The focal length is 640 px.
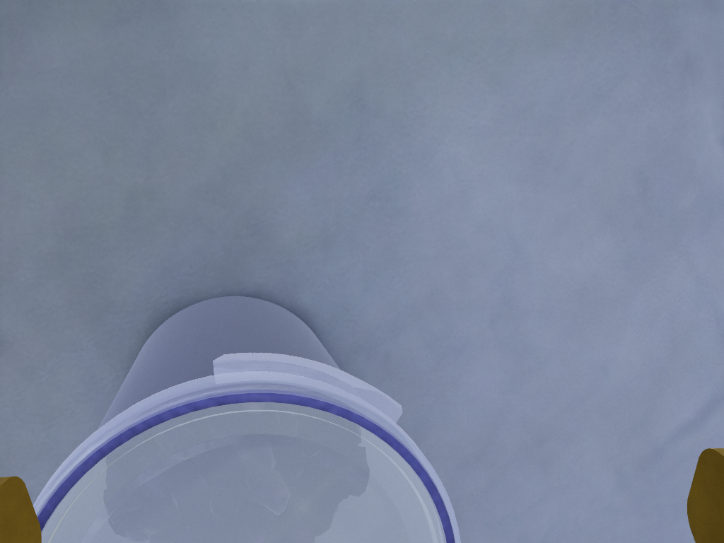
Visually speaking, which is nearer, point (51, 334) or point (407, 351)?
point (51, 334)

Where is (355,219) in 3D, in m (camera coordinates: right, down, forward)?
(-0.003, -0.023, 0.278)

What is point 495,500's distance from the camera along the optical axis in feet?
1.029

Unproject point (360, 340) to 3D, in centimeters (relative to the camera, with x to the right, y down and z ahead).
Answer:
(-0.1, 3.1, 28.6)

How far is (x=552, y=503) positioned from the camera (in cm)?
32.1

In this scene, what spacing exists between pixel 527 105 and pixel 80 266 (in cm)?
20.4

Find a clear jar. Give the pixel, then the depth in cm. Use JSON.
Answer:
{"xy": [285, 363], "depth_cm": 13.8}

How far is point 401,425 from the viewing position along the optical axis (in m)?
0.297

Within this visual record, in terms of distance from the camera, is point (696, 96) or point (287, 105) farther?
point (696, 96)

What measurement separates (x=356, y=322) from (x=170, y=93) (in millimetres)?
123

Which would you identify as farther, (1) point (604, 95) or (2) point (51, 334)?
(1) point (604, 95)

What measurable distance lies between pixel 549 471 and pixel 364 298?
0.132 metres

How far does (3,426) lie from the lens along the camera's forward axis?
25.9 cm

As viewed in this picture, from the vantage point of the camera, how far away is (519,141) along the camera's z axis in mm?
289

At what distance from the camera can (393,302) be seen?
0.942 ft

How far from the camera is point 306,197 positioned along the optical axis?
272mm

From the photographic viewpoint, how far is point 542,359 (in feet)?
1.010

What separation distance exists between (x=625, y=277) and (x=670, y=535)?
14.6 centimetres
